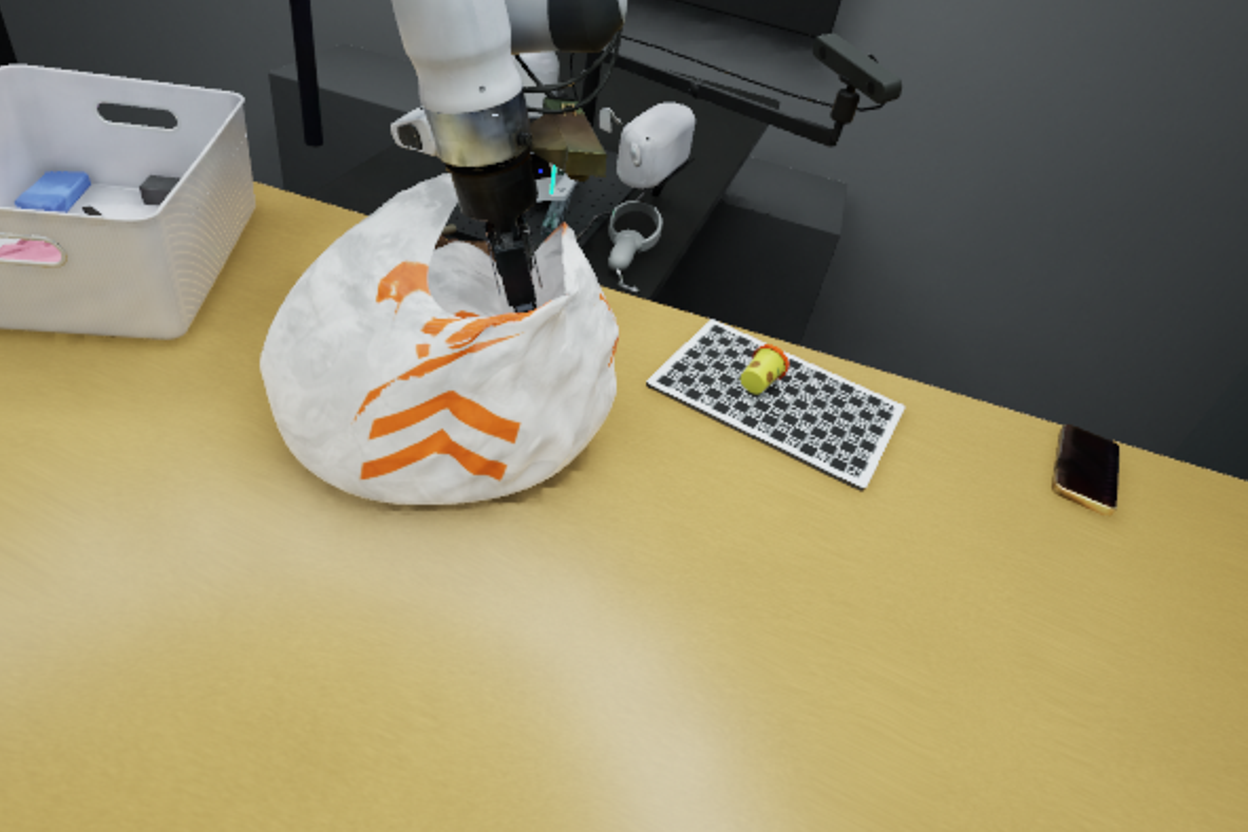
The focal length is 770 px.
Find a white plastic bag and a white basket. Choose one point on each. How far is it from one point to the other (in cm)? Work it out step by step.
White plastic bag: at (495, 414), depth ≈ 71.3 cm
White basket: at (131, 258), depth ≈ 80.7 cm
Gap across the image ≈ 43.3 cm
Depth gap = 80.7 − 71.3 = 9.4 cm
Straight-line distance = √(gap across the image² + depth gap²) = √(43.3² + 9.4²) = 44.3 cm
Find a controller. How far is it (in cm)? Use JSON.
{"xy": [624, 246], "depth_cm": 127.2}
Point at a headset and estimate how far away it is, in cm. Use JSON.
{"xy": [662, 155], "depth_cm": 120.1}
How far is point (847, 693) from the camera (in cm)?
70.0
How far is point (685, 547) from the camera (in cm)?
79.6
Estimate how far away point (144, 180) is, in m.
1.10
